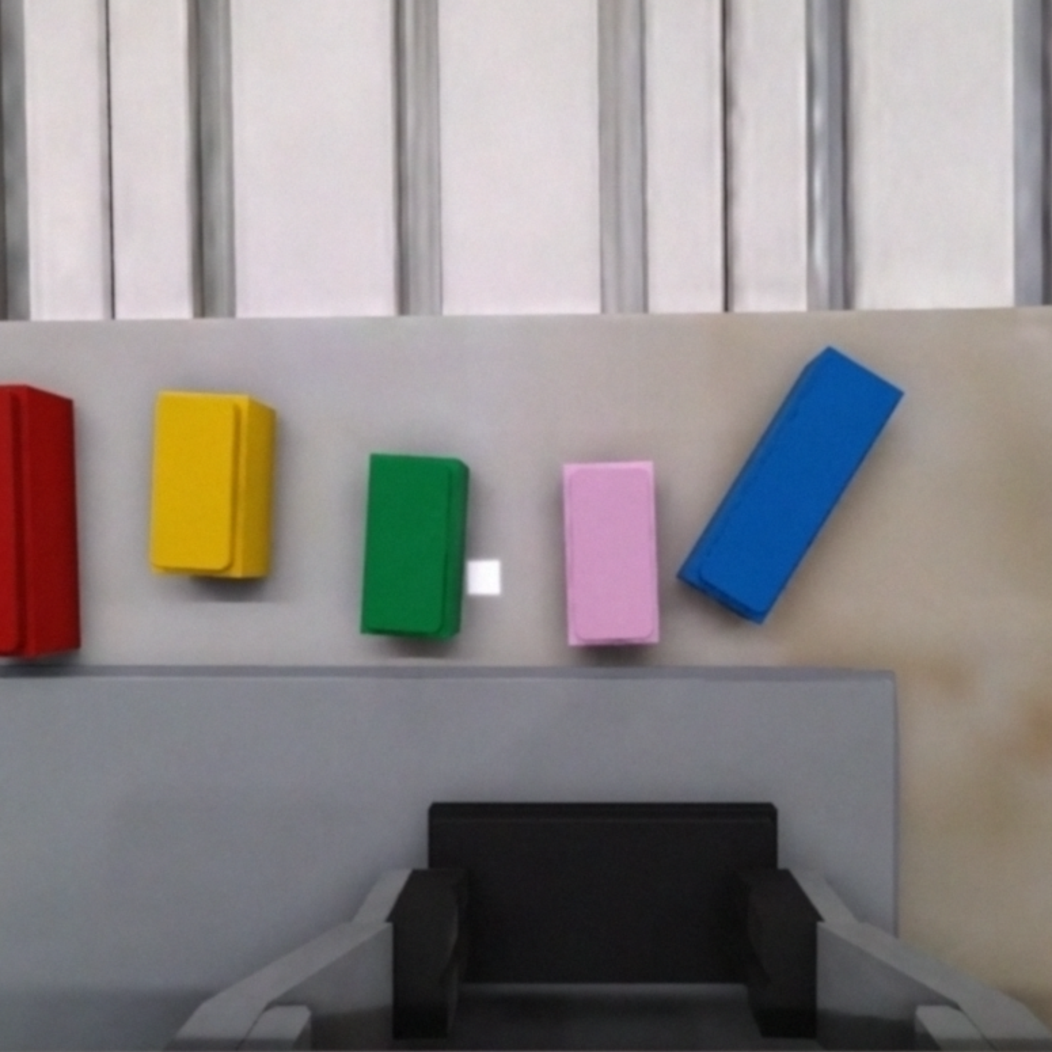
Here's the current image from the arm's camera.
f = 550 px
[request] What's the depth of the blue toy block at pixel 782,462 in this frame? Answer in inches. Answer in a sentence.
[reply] The z-distance from the camera to the blue toy block at pixel 782,462 is 3.7in.
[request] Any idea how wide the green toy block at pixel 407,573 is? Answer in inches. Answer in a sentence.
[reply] Side to side, the width of the green toy block at pixel 407,573 is about 0.7in.
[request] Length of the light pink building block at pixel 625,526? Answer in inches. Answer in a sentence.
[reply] The real-world length of the light pink building block at pixel 625,526 comes to approximately 1.2in.
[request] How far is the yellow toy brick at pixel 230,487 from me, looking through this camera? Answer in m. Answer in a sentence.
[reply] The camera sees the yellow toy brick at pixel 230,487 at a depth of 0.095m.
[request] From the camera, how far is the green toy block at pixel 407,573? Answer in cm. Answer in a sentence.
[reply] In camera coordinates, the green toy block at pixel 407,573 has a depth of 9.5cm.
